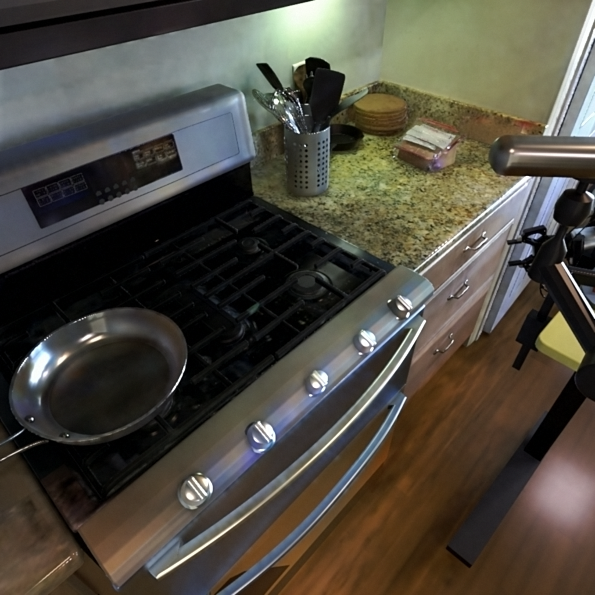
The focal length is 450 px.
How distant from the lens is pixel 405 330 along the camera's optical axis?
37.29 inches

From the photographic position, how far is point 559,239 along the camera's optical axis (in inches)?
16.18

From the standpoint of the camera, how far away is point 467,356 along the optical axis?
1.980 metres

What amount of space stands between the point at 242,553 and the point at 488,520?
2.973ft

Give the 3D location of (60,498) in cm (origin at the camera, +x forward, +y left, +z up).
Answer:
(63.0, 33.3, -28.2)

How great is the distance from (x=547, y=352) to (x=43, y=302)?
0.976 meters

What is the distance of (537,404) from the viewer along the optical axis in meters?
1.796

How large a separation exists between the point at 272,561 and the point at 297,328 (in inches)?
18.28

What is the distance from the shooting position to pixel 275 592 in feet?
4.173

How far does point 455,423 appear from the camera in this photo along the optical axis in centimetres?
173.8

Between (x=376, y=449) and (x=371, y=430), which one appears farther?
(x=371, y=430)

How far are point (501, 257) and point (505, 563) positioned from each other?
1.023m

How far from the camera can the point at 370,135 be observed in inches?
60.51

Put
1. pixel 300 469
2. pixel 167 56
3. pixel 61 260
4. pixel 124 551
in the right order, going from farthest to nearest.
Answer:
pixel 167 56
pixel 61 260
pixel 300 469
pixel 124 551

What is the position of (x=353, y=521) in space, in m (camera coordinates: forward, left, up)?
(1.477, -0.184, -0.737)

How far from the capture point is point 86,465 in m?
0.660

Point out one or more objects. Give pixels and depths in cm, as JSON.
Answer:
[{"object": "steel frying pan", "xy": [59, 378], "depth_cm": 75.9}, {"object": "black spatula", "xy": [326, 88], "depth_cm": 113.7}, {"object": "clear plastic package", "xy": [431, 148], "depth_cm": 130.6}, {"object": "black stove", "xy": [244, 315], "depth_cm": 87.5}]

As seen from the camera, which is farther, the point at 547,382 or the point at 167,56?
the point at 547,382
